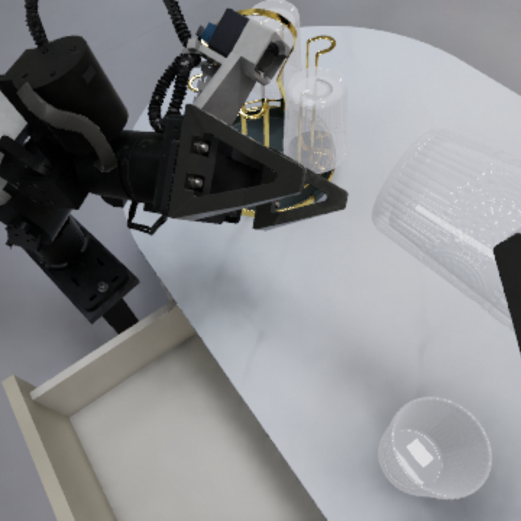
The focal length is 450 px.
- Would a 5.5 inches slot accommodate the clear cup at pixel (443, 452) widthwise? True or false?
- true
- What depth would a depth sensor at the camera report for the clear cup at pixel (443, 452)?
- 17.5 inches
